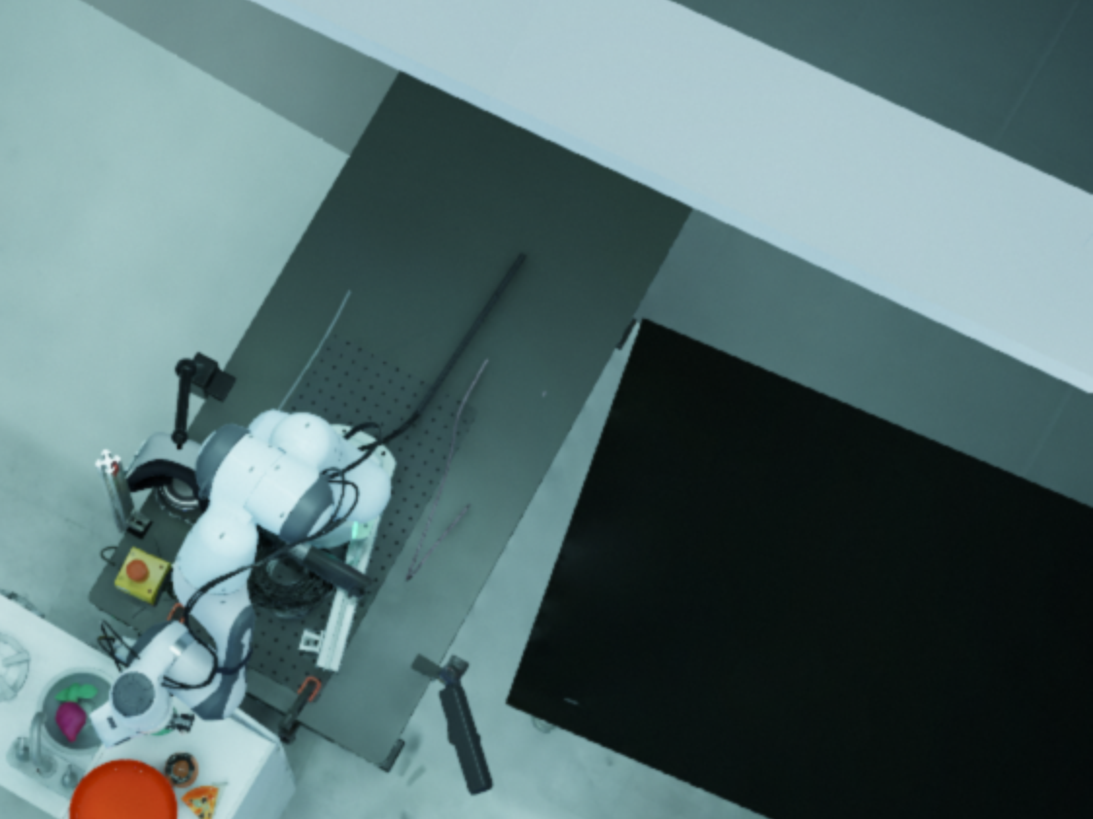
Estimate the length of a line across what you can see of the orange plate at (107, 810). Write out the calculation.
Real size ≈ 18.1 cm
Opposite edges: (68, 814), (176, 814)
Size in pixels = 176 − 68 = 108 px
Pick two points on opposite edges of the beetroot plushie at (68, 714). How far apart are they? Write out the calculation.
Real size ≈ 9.4 cm
Opposite edges: (62, 731), (79, 685)
Size in pixels = √((79 − 62)² + (731 − 685)²) = 49 px
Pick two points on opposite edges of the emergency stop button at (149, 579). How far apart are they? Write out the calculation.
Real size ≈ 9.2 cm
Opposite edges: (120, 565), (167, 588)
Size in pixels = √((167 − 120)² + (588 − 565)²) = 52 px
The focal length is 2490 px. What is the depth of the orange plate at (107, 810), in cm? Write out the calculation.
Distance from the camera = focal length × real size / size in pixels = 2490 × 18.1 / 108 = 417.3 cm
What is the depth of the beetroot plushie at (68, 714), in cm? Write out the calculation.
Distance from the camera = focal length × real size / size in pixels = 2490 × 9.4 / 49 = 477.7 cm
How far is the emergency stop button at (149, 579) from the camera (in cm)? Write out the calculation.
Distance from the camera = focal length × real size / size in pixels = 2490 × 9.2 / 52 = 440.5 cm
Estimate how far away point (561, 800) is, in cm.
503.7
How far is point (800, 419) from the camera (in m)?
4.509
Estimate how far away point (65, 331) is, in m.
5.235
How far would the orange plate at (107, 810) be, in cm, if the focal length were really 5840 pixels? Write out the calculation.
Distance from the camera = focal length × real size / size in pixels = 5840 × 18.1 / 108 = 978.7 cm
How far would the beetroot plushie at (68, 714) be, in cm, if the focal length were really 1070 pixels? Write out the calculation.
Distance from the camera = focal length × real size / size in pixels = 1070 × 9.4 / 49 = 205.3 cm
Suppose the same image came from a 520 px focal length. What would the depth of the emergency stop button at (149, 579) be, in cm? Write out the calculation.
Distance from the camera = focal length × real size / size in pixels = 520 × 9.2 / 52 = 92.0 cm
